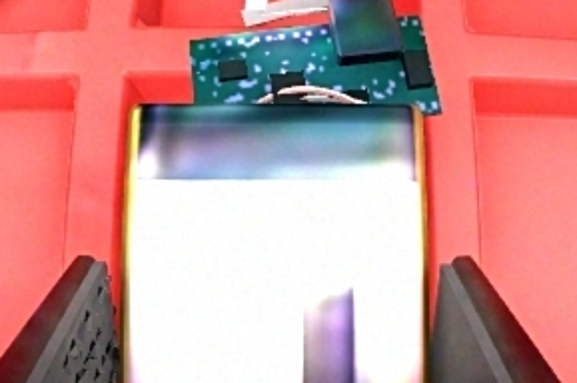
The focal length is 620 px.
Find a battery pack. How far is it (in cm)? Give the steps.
Position in the image: (244, 248)
Endpoints: (132, 108), (422, 122)
Size in pixels = √((422 − 132)² + (122 − 108)²) = 290 px
Real size ≈ 5.6 cm
Depth = focal length × real size ÷ size in pixels = 620 × 5.6 ÷ 290 = 12.0 cm
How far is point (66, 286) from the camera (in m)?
0.10
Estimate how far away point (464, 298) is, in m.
0.10
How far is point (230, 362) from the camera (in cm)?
10.5
